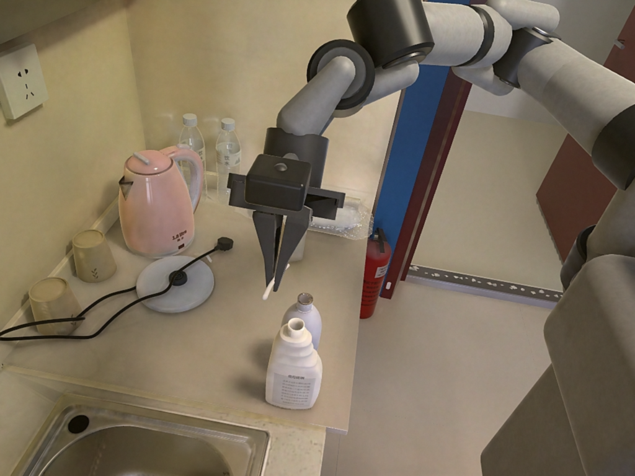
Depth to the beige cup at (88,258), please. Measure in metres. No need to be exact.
0.90
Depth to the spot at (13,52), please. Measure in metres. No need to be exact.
0.67
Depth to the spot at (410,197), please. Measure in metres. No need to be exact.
1.76
